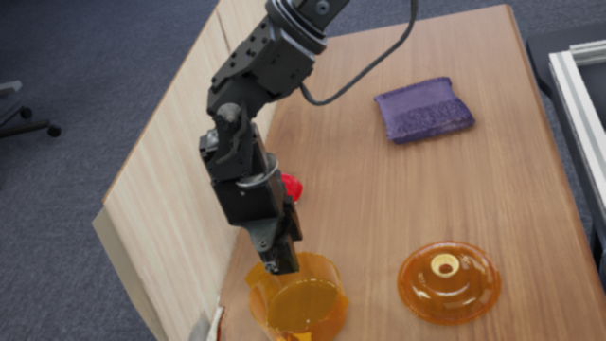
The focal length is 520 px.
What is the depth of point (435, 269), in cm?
45.0
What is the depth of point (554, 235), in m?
0.472
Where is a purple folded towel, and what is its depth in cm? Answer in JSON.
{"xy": [440, 105], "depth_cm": 62.8}
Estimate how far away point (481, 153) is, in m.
0.573
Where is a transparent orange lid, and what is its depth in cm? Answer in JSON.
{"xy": [454, 298], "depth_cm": 43.6}
